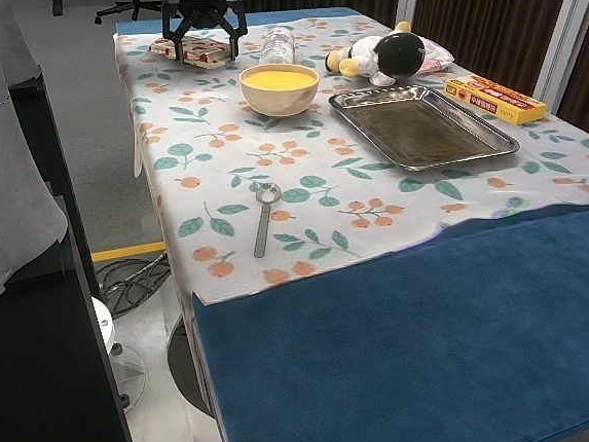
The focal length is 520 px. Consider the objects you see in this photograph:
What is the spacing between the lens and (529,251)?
51.0 cm

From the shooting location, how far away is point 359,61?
850 millimetres

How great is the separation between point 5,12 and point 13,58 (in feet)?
0.223

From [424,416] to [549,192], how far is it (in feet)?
1.152

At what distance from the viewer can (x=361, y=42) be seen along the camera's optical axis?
866mm

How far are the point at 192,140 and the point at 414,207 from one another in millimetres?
312

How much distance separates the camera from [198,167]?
24.95 inches

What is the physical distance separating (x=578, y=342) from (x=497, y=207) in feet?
0.612

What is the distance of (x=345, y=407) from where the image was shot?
361 millimetres

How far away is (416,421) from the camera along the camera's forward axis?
0.352 meters

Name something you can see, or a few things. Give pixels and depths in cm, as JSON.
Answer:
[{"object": "plush doll", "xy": [370, 52], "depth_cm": 85.4}, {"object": "clear grey spoon", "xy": [259, 192], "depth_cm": 58.3}, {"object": "silver metal tray", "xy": [434, 135], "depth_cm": 71.6}, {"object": "yellow food", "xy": [268, 75], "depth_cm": 78.2}]

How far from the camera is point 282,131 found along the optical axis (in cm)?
72.7

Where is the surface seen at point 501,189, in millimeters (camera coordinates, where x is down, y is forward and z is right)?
(-37, 605, 242)

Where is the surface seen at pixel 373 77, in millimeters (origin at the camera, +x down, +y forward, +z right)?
(-242, 868, 133)

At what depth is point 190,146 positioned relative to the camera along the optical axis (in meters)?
0.680

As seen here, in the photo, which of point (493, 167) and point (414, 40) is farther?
point (414, 40)

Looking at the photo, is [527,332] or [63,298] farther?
[63,298]

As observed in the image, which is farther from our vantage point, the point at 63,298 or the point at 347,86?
the point at 347,86
